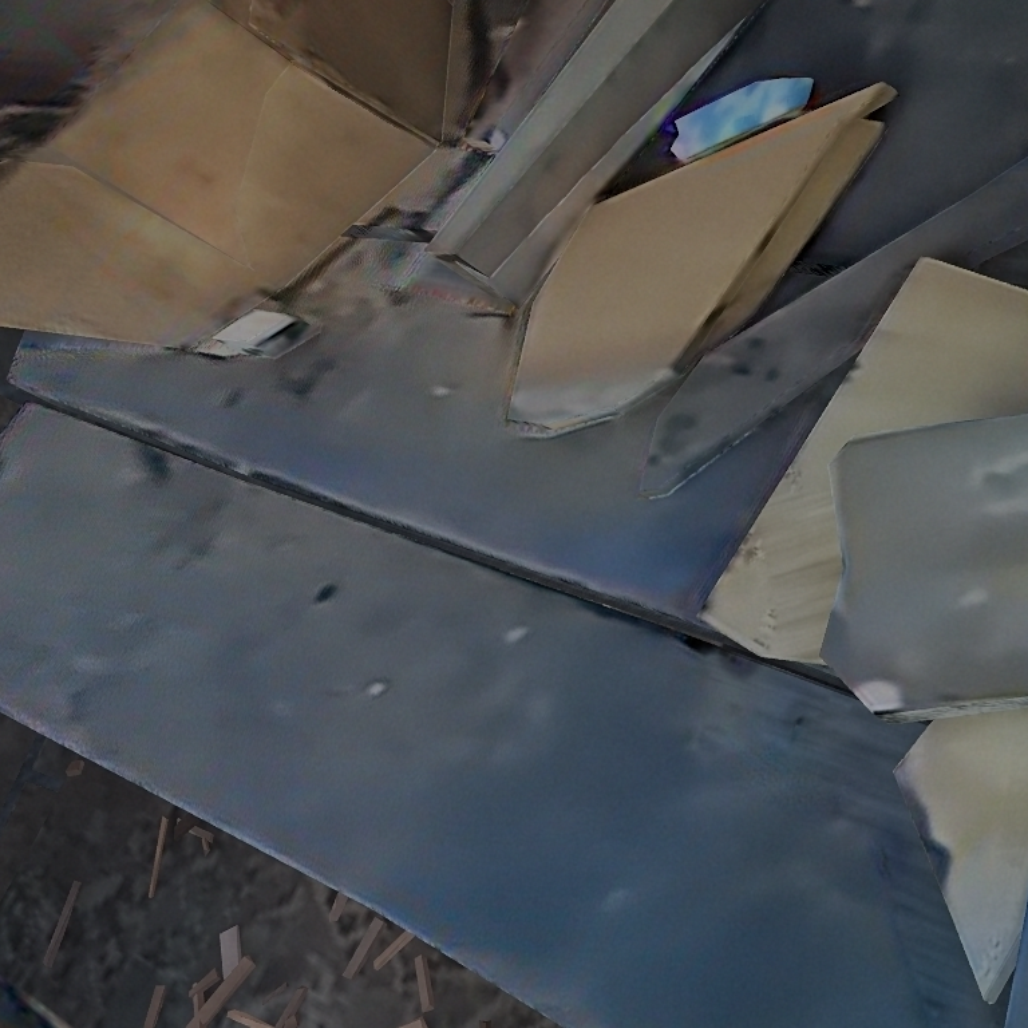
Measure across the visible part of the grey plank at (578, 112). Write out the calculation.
Real span ~ 6.7 cm
Edge pixels: (548, 88), (635, 158)
Apparent span = sqrt((635 - 548)**2 + (158 - 88)**2) = 112 px
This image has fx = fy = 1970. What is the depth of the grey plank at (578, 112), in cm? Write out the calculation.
Depth = focal length * real span / apparent span = 1970 * 6.7 / 112 = 117.8 cm
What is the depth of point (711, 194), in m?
1.133
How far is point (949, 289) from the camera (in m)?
0.972
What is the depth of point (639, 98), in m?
1.181
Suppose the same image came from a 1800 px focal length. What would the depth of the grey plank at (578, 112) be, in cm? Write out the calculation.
Depth = focal length * real span / apparent span = 1800 * 6.7 / 112 = 107.7 cm
